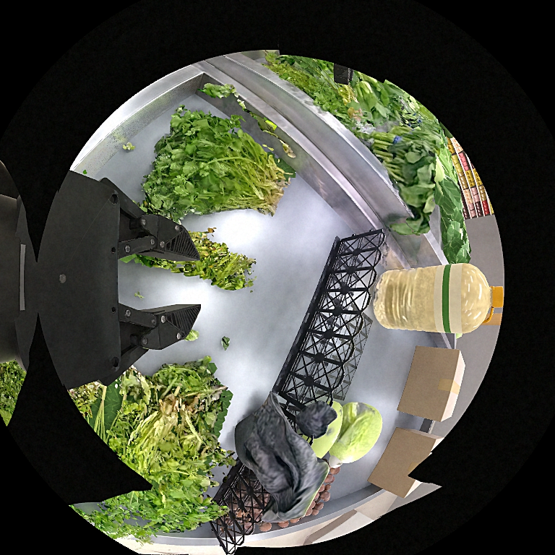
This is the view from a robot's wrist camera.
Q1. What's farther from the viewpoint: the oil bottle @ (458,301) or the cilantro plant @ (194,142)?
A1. The oil bottle.

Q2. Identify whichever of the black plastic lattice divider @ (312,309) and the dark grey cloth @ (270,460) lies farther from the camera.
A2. The black plastic lattice divider.

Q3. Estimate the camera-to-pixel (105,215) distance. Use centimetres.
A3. 6.2 cm.

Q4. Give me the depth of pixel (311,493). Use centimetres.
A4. 17.9 cm.

